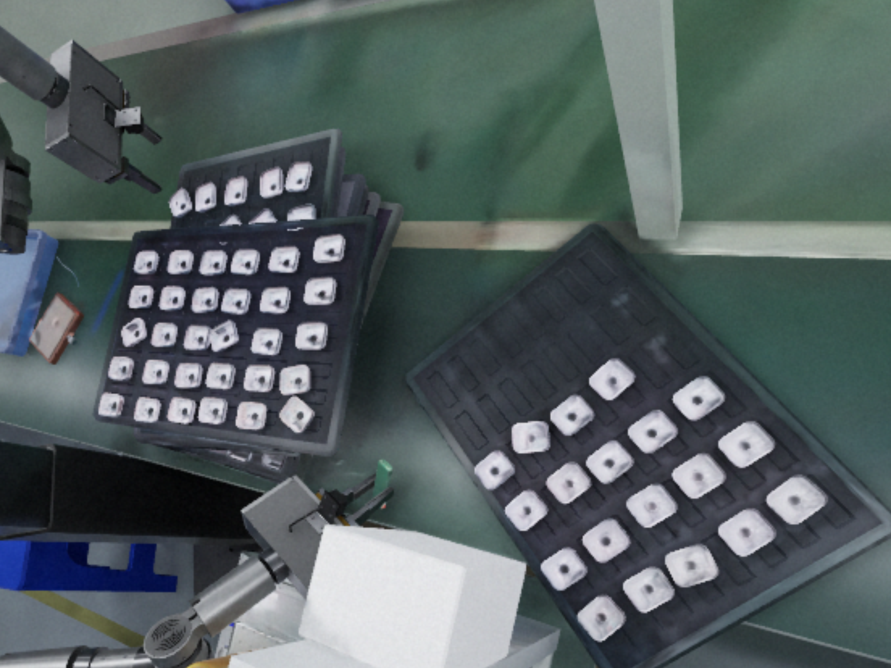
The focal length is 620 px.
When you look at this picture and think about how far things are from the camera, which would you say is nearer, the black tray near 525,367 or the white component near 796,492?
=> The white component
real length of the black tray near 525,367?
=> 0.443 metres
In the real world, how wide is the black tray near 525,367?
=> 0.309 metres
